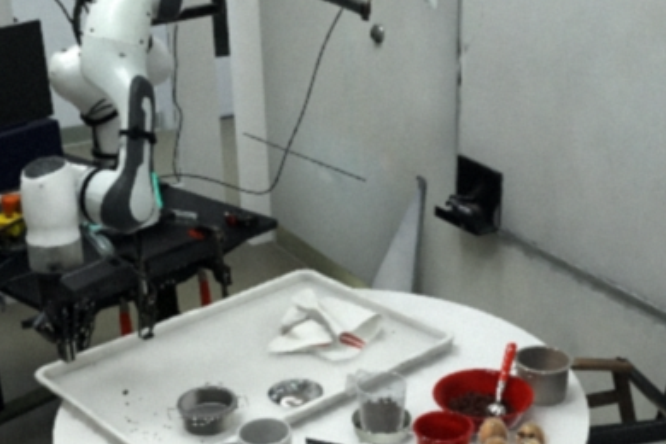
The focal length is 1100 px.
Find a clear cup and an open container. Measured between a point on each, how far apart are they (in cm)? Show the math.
Clear cup: at (388, 408), depth ≈ 175.6 cm
Open container: at (542, 368), depth ≈ 192.9 cm
Gap in the image plane ≈ 28.0 cm
Depth gap = 192.9 - 175.6 = 17.3 cm
Straight-line distance = sqrt(gap in the image plane^2 + depth gap^2) = sqrt(28.0^2 + 17.3^2) = 32.9 cm
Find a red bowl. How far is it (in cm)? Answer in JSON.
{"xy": [456, 383], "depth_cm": 186.6}
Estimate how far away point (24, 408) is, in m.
3.188
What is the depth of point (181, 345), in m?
2.092
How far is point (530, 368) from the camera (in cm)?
192.7
